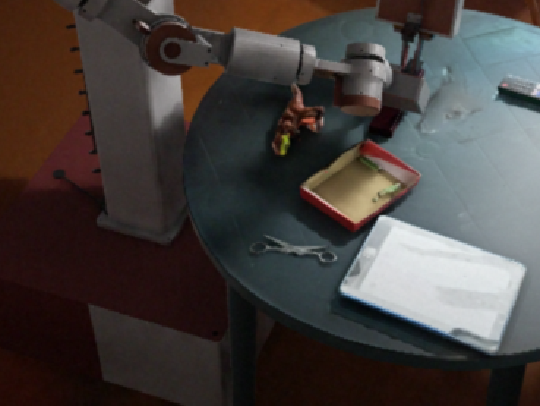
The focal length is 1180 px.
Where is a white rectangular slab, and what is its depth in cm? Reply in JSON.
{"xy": [447, 271], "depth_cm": 187.5}
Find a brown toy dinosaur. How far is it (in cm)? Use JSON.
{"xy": [289, 117], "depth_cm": 212.8}
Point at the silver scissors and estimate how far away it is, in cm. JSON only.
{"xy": [286, 249], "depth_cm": 192.6}
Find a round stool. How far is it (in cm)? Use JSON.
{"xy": [539, 24], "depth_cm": 333.6}
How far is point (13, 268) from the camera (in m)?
2.424
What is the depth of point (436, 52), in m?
2.308
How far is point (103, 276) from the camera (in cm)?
241.2
